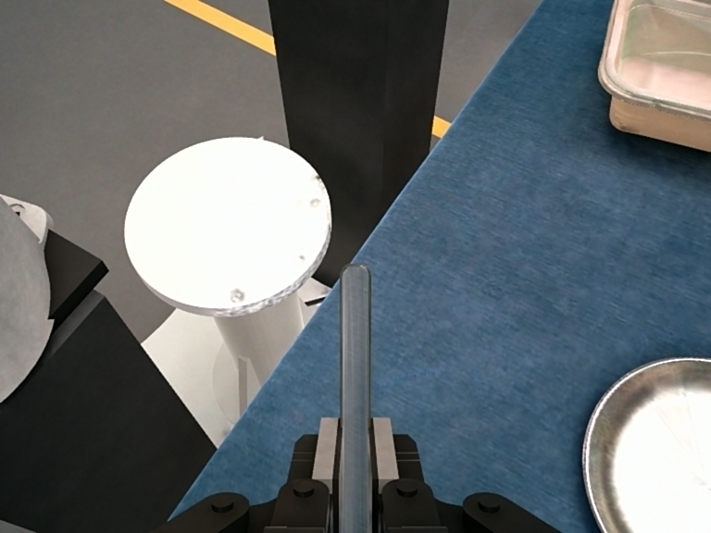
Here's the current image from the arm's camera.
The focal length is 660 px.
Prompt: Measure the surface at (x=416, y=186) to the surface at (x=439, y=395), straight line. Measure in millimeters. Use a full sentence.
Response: From the surface at (x=416, y=186) to the surface at (x=439, y=395) it is 148 millimeters.

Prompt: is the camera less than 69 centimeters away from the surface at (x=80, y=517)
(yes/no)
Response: Yes.

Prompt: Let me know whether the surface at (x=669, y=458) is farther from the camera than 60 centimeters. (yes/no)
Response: No.

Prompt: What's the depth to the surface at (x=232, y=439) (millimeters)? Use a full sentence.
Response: The z-distance from the camera to the surface at (x=232, y=439) is 369 millimeters.

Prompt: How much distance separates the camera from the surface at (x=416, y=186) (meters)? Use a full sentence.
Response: Looking through the camera, the surface at (x=416, y=186) is about 0.453 meters away.

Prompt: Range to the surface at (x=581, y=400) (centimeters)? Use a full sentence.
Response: Along the camera's viewing axis, the surface at (x=581, y=400) is 37.7 centimeters out.

